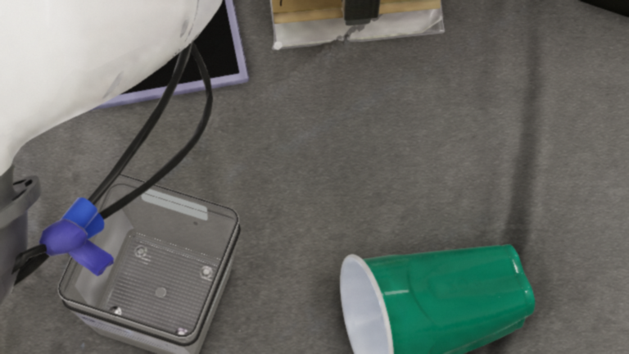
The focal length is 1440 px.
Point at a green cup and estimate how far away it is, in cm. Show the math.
Position in the image: (433, 304)
Edges: (342, 308), (533, 295)
Size in the image = √((533 - 342)² + (308 - 295)²) = 191 px
Real size ≈ 14.3 cm
Distance from the camera = focal length · real size / size in the image = 1440 · 14.3 / 191 = 107.8 cm
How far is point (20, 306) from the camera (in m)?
1.085
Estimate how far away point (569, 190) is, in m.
1.126
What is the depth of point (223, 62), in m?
1.168
